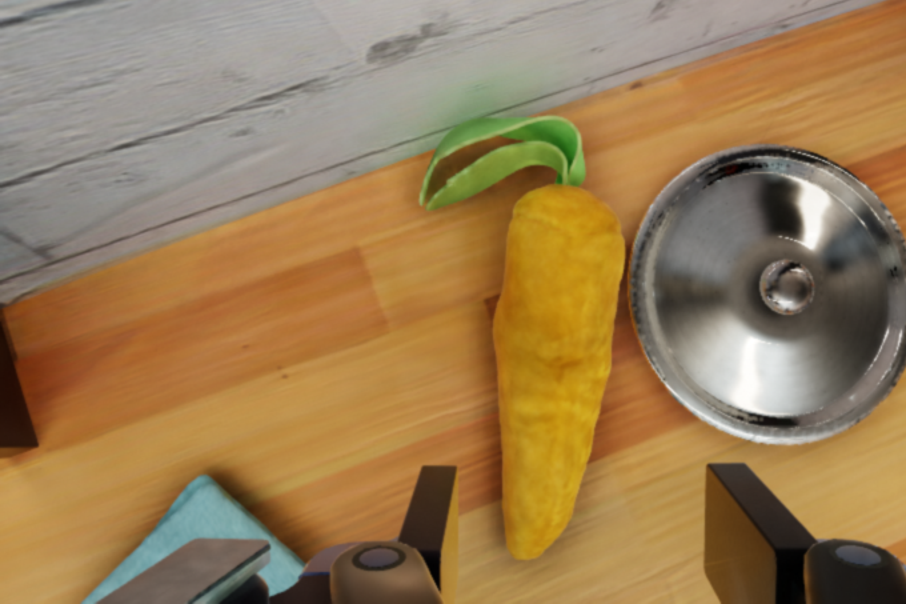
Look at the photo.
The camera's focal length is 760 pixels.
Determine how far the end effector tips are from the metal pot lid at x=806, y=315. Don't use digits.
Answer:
One hundred thirty-six millimetres
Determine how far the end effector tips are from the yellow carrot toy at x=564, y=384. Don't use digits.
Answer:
Sixty-eight millimetres
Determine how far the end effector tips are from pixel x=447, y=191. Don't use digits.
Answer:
One hundred nineteen millimetres
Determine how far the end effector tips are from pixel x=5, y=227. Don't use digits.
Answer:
One hundred fifty-five millimetres
